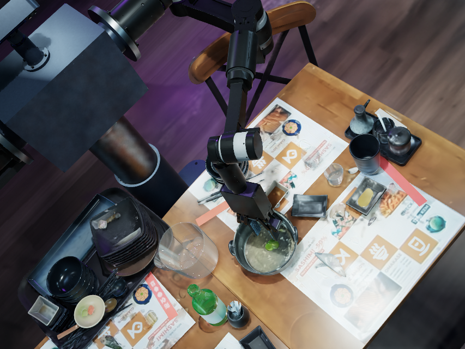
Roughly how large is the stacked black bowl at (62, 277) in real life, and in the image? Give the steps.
Real span: about 11.5 cm
Edges: (50, 292), (81, 262)
Span in pixels = sqrt((81 - 50)^2 + (292 - 262)^2) = 43 px
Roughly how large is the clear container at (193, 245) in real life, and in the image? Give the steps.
Real span: about 16.8 cm
Edges: (166, 230), (209, 273)
Span in pixels = sqrt((209 - 166)^2 + (273 - 230)^2) = 61 px
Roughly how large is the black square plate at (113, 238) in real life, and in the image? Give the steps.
Real span: about 15.7 cm
Edges: (93, 240), (141, 213)
Span in pixels = sqrt((141 - 93)^2 + (240 - 213)^2) = 55 px
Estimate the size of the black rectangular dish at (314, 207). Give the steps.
Real span: about 9.5 cm
Edges: (292, 205), (326, 206)
Span in pixels = sqrt((326 - 292)^2 + (206 - 205)^2) = 34 px
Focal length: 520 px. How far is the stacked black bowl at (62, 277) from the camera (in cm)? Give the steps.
Depth = focal length * real span / span in pixels = 520 * 11.5 / 43 = 139.1 cm
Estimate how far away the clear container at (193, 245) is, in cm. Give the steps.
Depth = focal length * real span / span in pixels = 520 * 16.8 / 61 = 143.2 cm
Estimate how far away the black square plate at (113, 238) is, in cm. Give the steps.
Depth = focal length * real span / span in pixels = 520 * 15.7 / 55 = 148.4 cm
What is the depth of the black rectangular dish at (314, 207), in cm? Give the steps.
Depth = focal length * real span / span in pixels = 520 * 9.5 / 34 = 145.3 cm
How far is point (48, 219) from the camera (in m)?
2.724
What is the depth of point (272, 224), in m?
1.290
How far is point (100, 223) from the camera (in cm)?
152.0
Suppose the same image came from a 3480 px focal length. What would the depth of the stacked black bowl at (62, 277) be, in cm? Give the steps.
Depth = focal length * real span / span in pixels = 3480 * 11.5 / 43 = 930.7 cm
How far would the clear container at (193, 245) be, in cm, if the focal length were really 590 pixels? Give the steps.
Depth = focal length * real span / span in pixels = 590 * 16.8 / 61 = 162.5 cm
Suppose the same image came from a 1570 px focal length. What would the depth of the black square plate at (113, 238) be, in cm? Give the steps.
Depth = focal length * real span / span in pixels = 1570 * 15.7 / 55 = 448.2 cm
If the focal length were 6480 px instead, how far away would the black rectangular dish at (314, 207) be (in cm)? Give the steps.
Depth = focal length * real span / span in pixels = 6480 * 9.5 / 34 = 1810.6 cm
